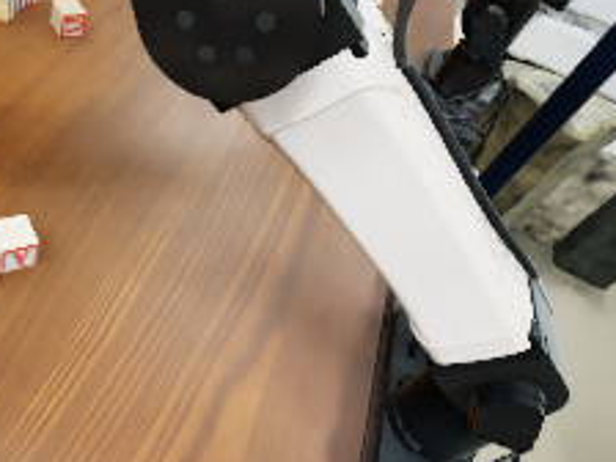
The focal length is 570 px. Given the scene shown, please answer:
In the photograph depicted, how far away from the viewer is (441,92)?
78.9cm

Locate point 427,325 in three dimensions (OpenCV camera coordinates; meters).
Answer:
(0.059, 0.051, 0.324)

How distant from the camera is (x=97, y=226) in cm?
47.4

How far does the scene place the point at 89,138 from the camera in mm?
537

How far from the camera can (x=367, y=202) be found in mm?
269

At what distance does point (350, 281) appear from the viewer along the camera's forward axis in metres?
0.562

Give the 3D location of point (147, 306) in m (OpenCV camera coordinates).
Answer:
(-0.133, 0.062, 0.445)

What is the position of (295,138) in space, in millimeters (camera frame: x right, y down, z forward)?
(-8, -37, 242)

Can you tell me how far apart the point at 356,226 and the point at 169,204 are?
0.951 feet

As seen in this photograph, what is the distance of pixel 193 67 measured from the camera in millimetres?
203

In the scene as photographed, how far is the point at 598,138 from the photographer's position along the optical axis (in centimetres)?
176.2

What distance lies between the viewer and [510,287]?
314 mm

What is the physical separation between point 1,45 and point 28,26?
0.053 m

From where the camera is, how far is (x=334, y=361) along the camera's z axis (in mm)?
493
